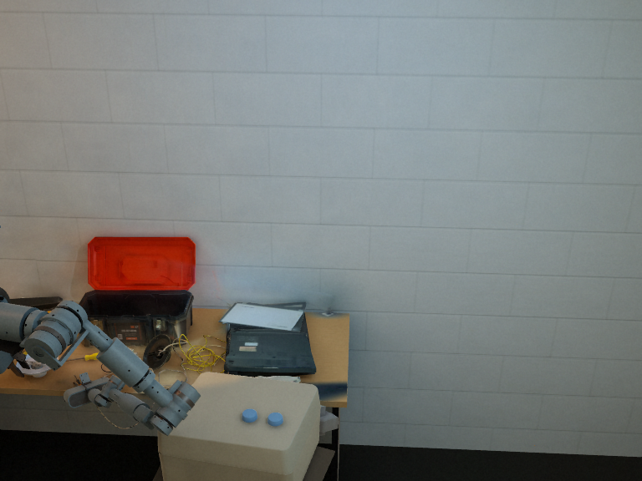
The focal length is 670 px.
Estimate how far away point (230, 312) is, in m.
2.735
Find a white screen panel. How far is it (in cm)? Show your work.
Pixel: (265, 320)
Edges: (226, 312), (298, 320)
Size in pixels = √((298 − 226)² + (320 − 312)²) = 72 px
Physical size ≈ 30.6 cm
Distance from the camera = focal length × physical size / size in pixels = 670 × 30.6 / 72 = 284.8 cm
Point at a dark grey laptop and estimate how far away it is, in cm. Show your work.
Pixel: (261, 341)
Edges: (226, 350), (310, 349)
Size in pixels = √((310 − 226)² + (350 − 349)²) = 84 px
Physical size ≈ 30.6 cm
Distance from the camera = focal length × physical size / size in pixels = 670 × 30.6 / 84 = 244.1 cm
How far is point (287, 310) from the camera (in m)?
2.755
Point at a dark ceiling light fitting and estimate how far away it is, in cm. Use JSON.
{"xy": [155, 351], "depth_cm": 249.2}
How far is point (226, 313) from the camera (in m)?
2.728
